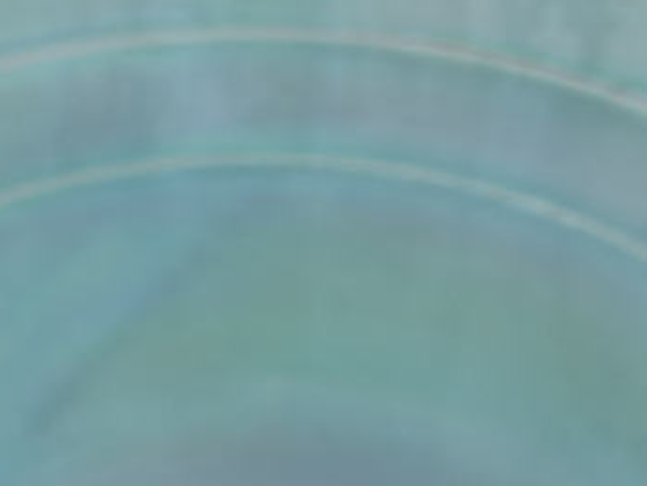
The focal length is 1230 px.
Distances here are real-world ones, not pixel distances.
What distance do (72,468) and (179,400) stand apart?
0.012 metres

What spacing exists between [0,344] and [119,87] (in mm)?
25

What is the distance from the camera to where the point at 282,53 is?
10.2cm

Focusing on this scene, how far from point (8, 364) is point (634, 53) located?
5.8 cm

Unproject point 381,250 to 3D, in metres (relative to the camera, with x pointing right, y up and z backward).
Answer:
(0.005, -0.001, -0.109)

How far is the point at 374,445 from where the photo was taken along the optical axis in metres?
0.120

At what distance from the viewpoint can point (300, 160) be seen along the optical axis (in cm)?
10.6

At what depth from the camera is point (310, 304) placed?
11.3 cm

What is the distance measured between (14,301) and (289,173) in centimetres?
2.6

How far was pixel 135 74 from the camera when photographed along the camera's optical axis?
10.1 cm

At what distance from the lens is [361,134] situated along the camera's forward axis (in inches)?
4.11

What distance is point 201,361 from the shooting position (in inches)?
4.56

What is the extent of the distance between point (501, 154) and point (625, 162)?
0.41 inches

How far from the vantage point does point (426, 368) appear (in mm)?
114

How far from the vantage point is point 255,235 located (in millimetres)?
110

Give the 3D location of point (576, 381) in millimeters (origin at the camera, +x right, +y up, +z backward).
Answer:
(22, -12, -105)

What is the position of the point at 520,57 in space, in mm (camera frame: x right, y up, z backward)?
(15, 15, -98)
